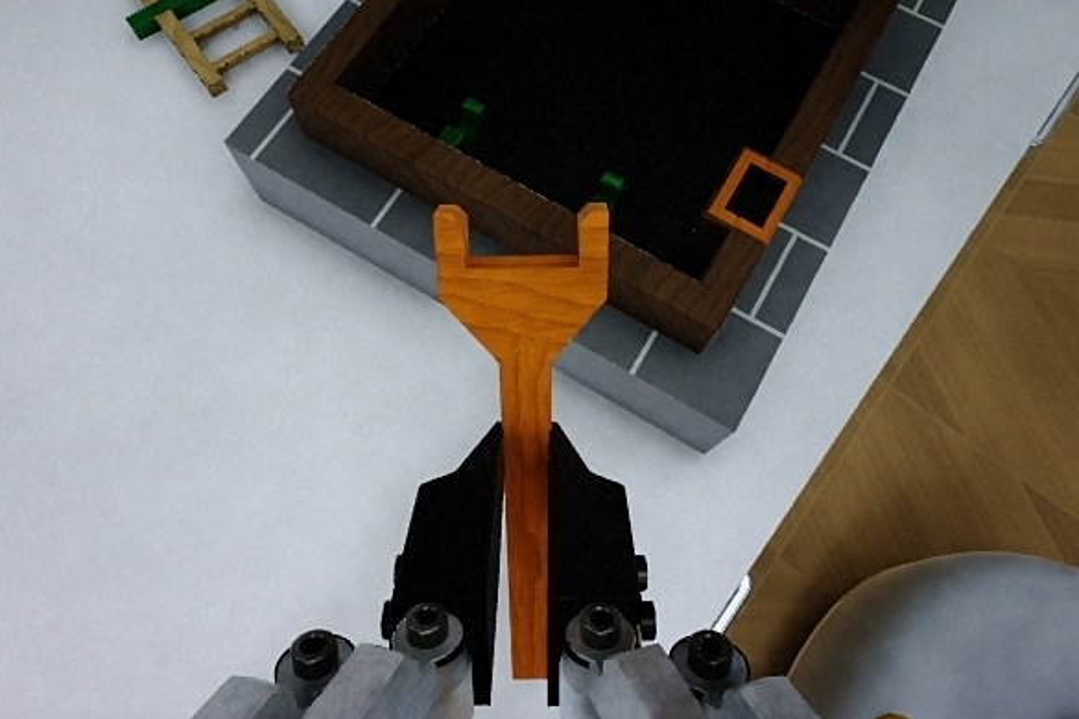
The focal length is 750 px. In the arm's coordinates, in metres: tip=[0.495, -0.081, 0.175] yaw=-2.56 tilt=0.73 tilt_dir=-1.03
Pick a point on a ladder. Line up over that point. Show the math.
Ladder: at (266, 8)
Where the gripper would land: (522, 494)
Error right in the picture ≈ -0.108 m
Error up in the picture ≈ 0.196 m
Picture right, in the arm's axes = (cos(yaw), sin(yaw)) = (cos(-2.56), sin(-2.56)) = (-0.836, -0.549)
Picture up, in the arm's axes = (-sin(yaw), cos(yaw)) = (0.549, -0.836)
Move = error right * picture right + error up * picture up = -0.108 * (-0.836, -0.549) + 0.196 * (0.549, -0.836) = (0.198, -0.105) m
Goal = tip + move = (0.495, -0.081) + (0.198, -0.105) = (0.693, -0.186) m
Length of the move = sqrt(0.198^2 + (-0.105)^2) = 0.224 m
Lined up already (within 0.02 m)? 0.224 >= 0.02, so no
